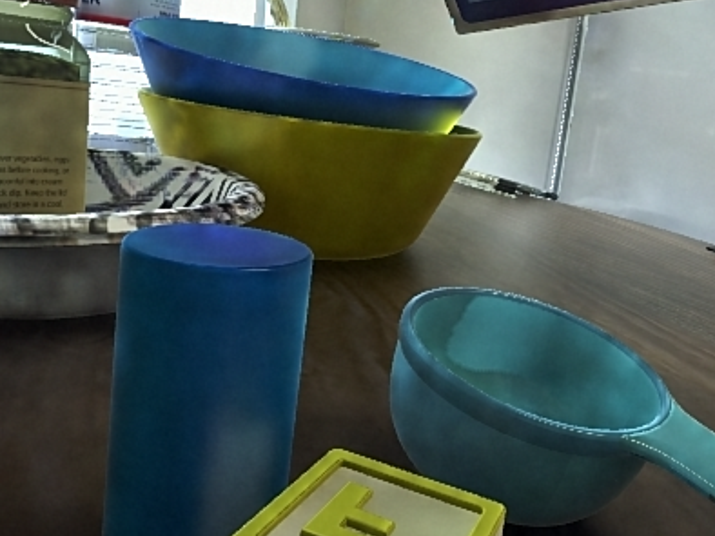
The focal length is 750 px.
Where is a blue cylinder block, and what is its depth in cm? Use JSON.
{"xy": [242, 324], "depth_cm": 10.7}
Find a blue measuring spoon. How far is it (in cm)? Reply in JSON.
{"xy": [496, 404], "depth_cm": 13.7}
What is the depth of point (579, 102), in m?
1.71
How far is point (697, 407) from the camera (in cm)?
23.9
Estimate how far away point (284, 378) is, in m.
0.12
